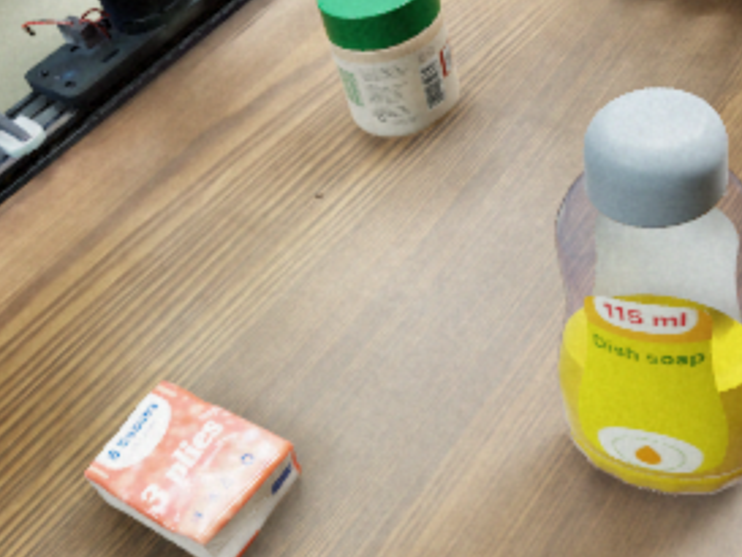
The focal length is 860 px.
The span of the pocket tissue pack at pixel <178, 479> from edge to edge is 0.074 m.
